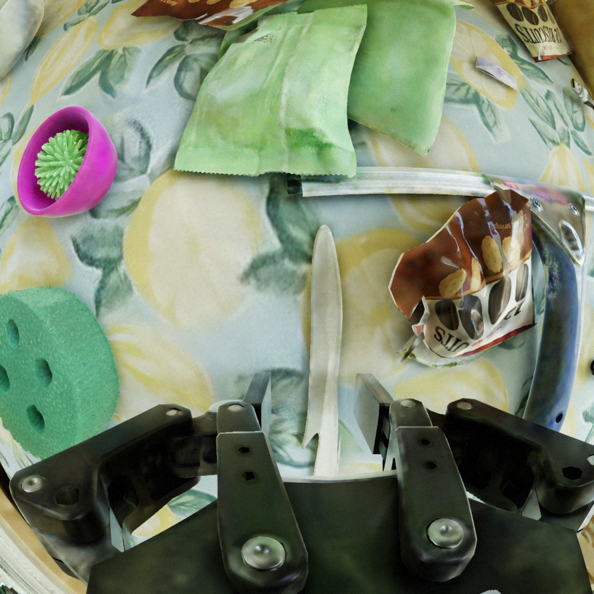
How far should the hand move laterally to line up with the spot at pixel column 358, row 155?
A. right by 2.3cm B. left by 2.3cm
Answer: A. right by 2.3cm
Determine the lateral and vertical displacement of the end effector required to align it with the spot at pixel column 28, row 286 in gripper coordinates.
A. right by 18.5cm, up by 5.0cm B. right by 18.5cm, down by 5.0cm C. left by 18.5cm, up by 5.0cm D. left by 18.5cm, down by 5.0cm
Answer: C. left by 18.5cm, up by 5.0cm
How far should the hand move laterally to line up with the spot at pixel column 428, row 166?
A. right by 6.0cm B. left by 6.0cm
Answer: A. right by 6.0cm
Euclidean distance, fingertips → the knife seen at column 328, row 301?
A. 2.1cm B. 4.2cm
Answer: B. 4.2cm
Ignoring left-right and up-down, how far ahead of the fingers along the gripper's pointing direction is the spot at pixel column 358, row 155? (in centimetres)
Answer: 0.8cm
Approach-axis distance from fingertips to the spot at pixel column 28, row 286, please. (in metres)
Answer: 0.009m
